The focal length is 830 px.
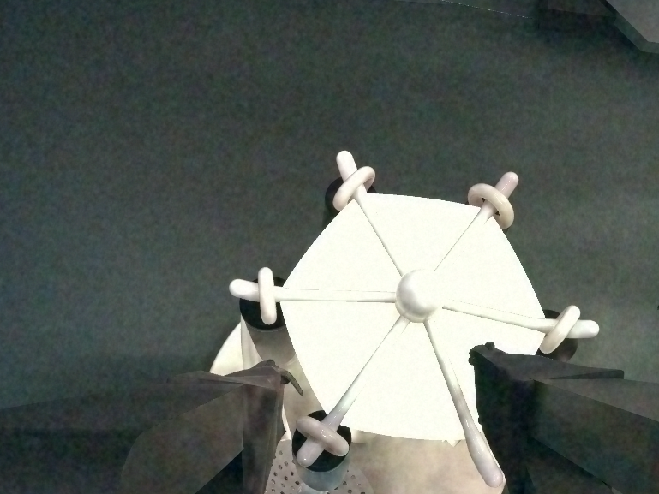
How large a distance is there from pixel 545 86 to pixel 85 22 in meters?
0.25

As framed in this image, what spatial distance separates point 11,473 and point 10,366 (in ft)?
1.08

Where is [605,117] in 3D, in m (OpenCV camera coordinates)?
(0.147, -0.069, 0.435)

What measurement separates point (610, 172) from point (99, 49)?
0.27 m

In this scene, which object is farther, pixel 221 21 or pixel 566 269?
pixel 221 21

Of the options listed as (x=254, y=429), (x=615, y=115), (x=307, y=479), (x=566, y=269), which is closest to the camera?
(x=254, y=429)

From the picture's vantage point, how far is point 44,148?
0.42 m

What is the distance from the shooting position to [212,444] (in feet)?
0.34

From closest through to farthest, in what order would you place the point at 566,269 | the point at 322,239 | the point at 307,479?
the point at 322,239 < the point at 307,479 < the point at 566,269

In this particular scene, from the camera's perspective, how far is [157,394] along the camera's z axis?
0.11 m

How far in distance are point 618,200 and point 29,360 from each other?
294 mm

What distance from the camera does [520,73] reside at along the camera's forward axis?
17.42 inches

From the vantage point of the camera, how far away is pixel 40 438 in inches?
3.06

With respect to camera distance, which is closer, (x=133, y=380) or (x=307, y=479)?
(x=307, y=479)

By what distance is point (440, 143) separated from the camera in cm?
42.6

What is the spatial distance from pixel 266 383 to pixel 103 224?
29.2 centimetres

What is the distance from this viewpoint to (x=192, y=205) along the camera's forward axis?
1.344ft

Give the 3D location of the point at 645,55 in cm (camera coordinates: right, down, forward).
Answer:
(17.4, -10.6, 45.0)

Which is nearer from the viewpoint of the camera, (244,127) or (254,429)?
(254,429)

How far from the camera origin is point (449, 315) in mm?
184

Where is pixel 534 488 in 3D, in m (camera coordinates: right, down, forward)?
(0.031, 0.036, 0.123)

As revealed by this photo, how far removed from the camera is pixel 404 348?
183 millimetres

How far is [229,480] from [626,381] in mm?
60
